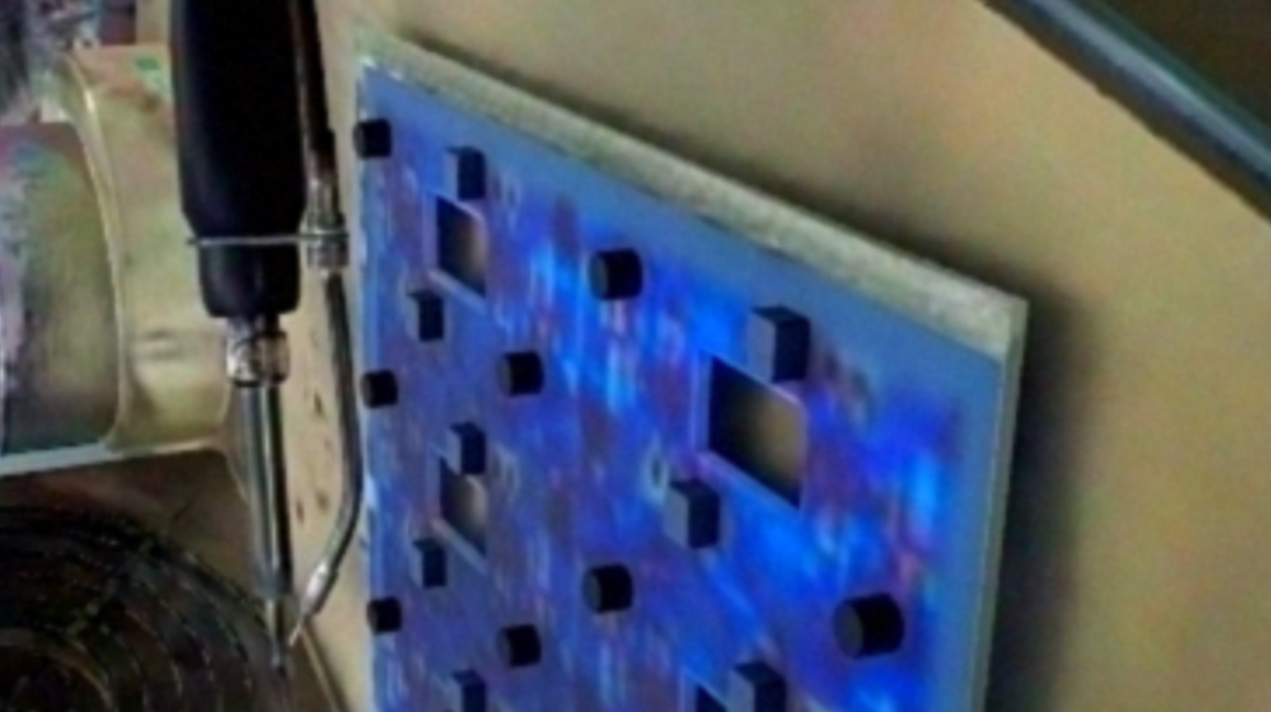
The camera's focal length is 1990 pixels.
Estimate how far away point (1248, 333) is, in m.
0.148
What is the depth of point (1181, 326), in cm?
15.4
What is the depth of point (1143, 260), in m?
0.157
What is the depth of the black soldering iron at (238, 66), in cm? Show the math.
True size ≈ 2.6 cm
Opposite edges: (171, 76), (320, 56)
Size in pixels = √((320 - 171)² + (76 - 56)²) = 150 px
Distance from the camera = focal length × true size / size in pixels = 1990 × 2.6 / 150 = 34.5 cm
